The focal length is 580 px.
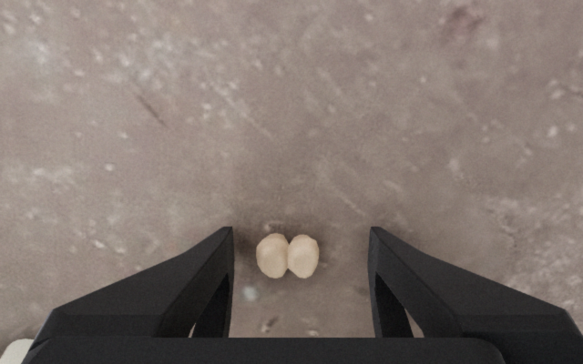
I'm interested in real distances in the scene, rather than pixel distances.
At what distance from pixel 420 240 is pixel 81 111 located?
100 mm

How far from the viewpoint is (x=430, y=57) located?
145mm

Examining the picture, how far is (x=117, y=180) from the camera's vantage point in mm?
160

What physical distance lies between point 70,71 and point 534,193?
128 mm

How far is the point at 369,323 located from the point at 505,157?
0.067 meters

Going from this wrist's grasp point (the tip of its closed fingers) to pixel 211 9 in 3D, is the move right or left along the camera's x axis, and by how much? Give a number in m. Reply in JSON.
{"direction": "left", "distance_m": 0.022}

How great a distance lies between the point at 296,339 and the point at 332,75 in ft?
0.262

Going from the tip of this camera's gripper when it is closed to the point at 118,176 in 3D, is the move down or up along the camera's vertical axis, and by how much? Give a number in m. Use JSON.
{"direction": "up", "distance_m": 0.020}

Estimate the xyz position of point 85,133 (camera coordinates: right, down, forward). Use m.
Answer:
(-0.054, -0.013, 0.153)

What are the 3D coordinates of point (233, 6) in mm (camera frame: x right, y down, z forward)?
(-14, -42, 139)

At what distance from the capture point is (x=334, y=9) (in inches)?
5.49

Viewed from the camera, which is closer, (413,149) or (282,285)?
(413,149)

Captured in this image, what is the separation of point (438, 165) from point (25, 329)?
5.36 inches

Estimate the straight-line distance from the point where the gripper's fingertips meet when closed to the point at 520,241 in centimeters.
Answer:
6.4

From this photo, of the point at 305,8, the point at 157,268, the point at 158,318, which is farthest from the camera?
the point at 305,8

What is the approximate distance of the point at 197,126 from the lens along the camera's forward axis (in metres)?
0.153

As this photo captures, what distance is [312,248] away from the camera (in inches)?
6.32

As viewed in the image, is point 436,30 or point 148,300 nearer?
point 148,300

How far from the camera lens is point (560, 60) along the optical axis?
5.75 inches

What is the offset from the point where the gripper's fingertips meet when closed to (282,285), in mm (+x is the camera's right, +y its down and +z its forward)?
(-5, 13, 10)

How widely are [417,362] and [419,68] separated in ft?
0.279

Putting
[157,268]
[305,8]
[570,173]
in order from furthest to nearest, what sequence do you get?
[570,173], [305,8], [157,268]

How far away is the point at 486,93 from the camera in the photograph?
150mm

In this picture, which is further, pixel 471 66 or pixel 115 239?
pixel 115 239

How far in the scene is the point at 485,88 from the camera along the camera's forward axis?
149 mm

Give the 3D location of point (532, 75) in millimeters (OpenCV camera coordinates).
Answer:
(61, -27, 148)

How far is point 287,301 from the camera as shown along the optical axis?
18.0cm
